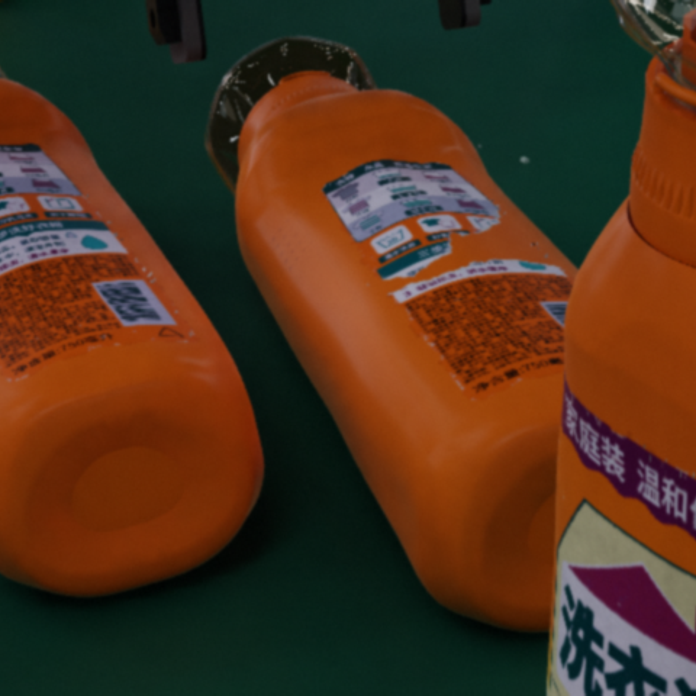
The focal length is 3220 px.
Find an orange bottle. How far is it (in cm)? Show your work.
Position in the image: (403, 212)
Opposite edges: (325, 404), (574, 266)
Size in the image = √((574 − 325)² + (404 − 266)²) = 285 px
Real size ≈ 8.2 cm
Distance = focal length × real size / size in the image = 3220 × 8.2 / 285 = 92.6 cm
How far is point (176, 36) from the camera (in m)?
1.02
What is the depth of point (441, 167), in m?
1.00
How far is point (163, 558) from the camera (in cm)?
89.2
